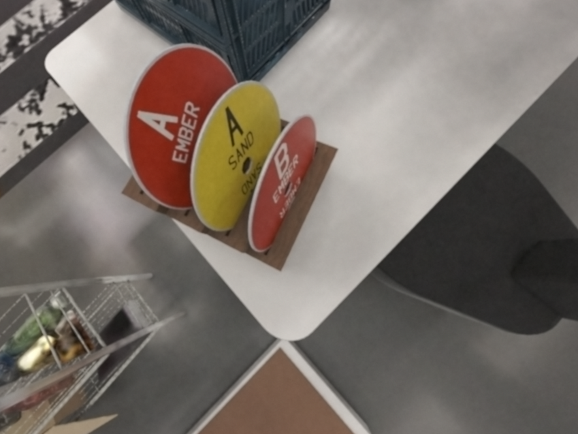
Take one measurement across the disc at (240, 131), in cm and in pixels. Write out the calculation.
True span ≈ 10.6 cm
Endpoints: (198, 216), (264, 85)
Span in the image = √((264 − 198)² + (216 − 85)²) = 147 px
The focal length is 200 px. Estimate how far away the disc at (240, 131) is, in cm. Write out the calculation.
Distance = focal length × true span ÷ span in the image = 200 × 10.6 ÷ 147 = 14.4 cm
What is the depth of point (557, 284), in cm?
48.3
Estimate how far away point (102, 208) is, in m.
1.121
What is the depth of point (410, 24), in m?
0.286
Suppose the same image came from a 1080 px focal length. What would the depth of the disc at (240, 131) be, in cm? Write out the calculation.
Distance = focal length × true span ÷ span in the image = 1080 × 10.6 ÷ 147 = 77.9 cm
